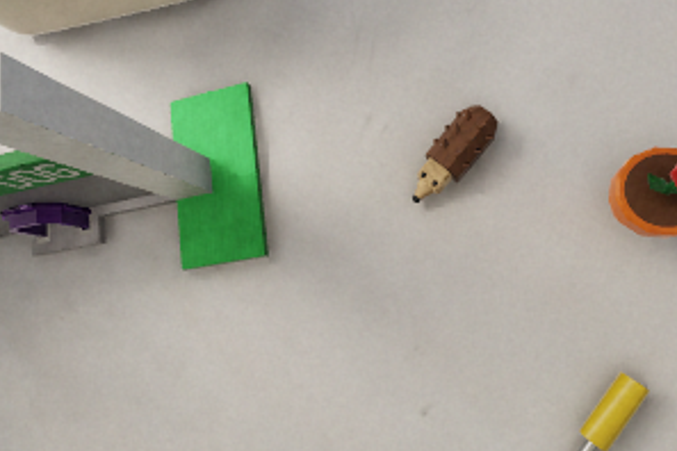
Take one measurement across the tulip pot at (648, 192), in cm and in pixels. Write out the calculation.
Physical size: about 4.6 cm
Opposite edges: (663, 238), (673, 148)
Apparent size = sqrt((673 - 663)^2 + (238 - 148)^2) = 91 px
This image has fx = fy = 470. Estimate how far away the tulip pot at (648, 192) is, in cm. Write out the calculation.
Distance from the camera = focal length * physical size / apparent size = 470 * 4.6 / 91 = 23.8 cm
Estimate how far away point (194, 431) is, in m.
0.329
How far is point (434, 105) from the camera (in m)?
0.321
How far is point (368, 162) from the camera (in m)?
0.327
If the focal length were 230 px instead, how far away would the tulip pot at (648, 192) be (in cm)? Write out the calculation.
Distance from the camera = focal length * physical size / apparent size = 230 * 4.6 / 91 = 11.6 cm
